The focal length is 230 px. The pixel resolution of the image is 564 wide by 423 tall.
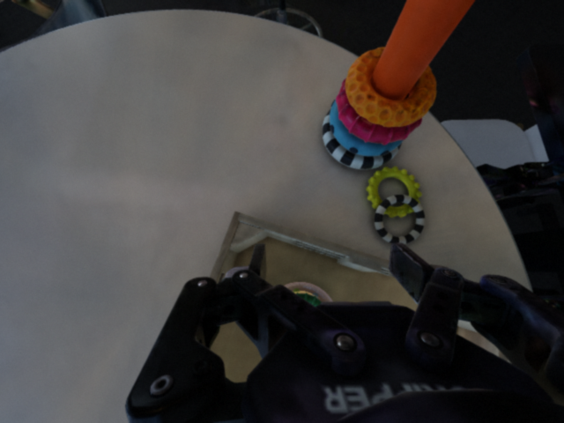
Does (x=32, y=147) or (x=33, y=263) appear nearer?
(x=33, y=263)

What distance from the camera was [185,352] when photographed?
6.9 cm

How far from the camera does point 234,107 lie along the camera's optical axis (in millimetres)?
329

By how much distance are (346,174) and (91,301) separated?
0.346 metres

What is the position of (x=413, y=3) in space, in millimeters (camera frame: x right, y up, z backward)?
(89, 140, -152)

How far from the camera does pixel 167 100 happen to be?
332 mm

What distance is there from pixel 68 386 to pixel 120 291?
0.338ft

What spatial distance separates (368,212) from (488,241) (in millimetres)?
150

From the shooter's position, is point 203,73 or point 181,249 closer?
point 181,249

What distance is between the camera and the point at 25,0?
1.118 m

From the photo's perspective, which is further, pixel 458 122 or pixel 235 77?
pixel 458 122

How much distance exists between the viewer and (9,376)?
0.246 meters

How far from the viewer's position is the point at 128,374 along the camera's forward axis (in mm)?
246

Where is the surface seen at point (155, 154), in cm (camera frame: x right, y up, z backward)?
(-17.2, 7.7, -31.0)

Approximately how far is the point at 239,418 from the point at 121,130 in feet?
1.230

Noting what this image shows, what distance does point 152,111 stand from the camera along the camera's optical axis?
12.89 inches

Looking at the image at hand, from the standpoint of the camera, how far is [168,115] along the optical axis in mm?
326
